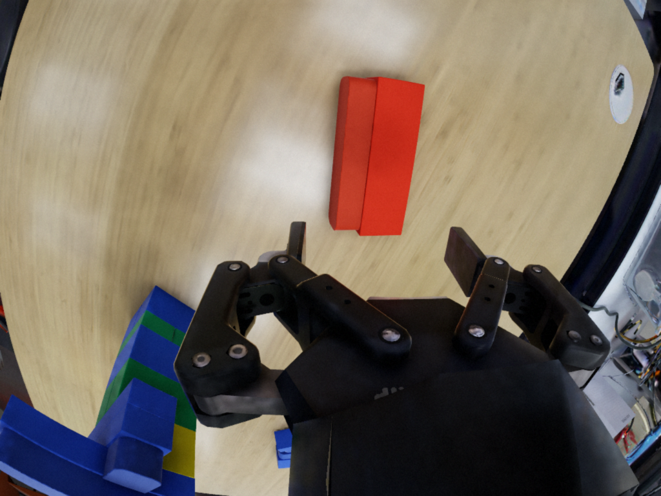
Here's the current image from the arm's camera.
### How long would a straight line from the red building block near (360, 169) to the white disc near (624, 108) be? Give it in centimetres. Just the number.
45.4

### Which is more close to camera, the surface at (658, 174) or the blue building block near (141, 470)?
blue building block near (141, 470)

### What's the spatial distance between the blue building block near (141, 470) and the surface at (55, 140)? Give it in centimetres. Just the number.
25.7

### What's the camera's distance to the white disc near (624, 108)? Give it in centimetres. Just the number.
28.7

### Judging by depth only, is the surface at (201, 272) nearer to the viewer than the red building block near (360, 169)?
no

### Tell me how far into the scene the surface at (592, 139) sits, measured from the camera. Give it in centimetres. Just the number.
30.3

